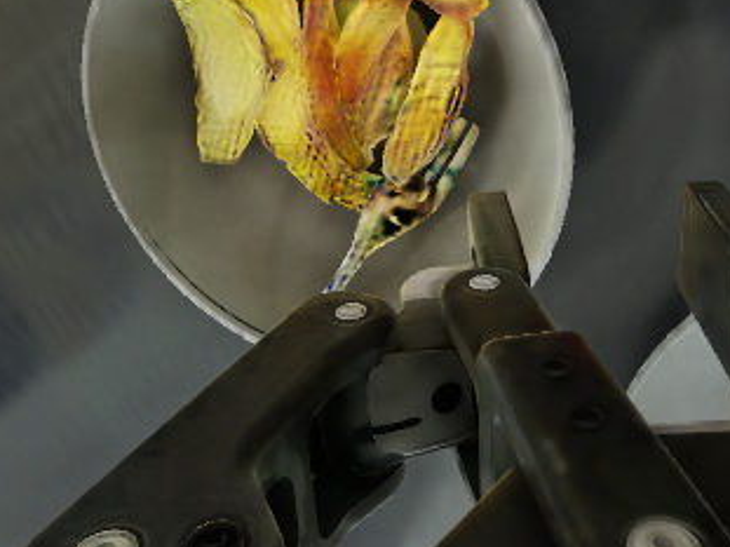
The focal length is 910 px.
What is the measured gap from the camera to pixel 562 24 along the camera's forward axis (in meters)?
0.263

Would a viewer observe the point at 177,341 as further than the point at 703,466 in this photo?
Yes

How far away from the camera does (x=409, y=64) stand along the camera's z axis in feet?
0.851

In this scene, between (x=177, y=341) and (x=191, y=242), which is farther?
(x=177, y=341)

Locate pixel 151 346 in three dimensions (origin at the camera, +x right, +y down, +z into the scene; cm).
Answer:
(-9.0, 3.0, 38.8)

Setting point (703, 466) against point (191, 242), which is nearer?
point (703, 466)

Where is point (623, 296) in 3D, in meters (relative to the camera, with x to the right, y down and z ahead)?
(0.084, 0.008, 0.293)

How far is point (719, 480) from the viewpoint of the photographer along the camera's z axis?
0.087 m

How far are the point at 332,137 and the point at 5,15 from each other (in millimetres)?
152

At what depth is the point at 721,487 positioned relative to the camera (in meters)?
0.086

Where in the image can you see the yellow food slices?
(339,90)

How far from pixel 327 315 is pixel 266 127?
0.172m

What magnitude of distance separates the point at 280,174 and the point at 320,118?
3.6 centimetres

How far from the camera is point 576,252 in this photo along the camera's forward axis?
0.293 m

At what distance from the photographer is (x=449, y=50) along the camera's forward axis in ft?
0.783

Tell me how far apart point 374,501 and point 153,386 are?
29.1 centimetres

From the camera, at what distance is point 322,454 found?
0.130 m

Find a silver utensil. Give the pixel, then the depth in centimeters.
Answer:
[383, 214], 27.1 centimeters

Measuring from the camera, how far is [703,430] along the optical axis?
96 mm
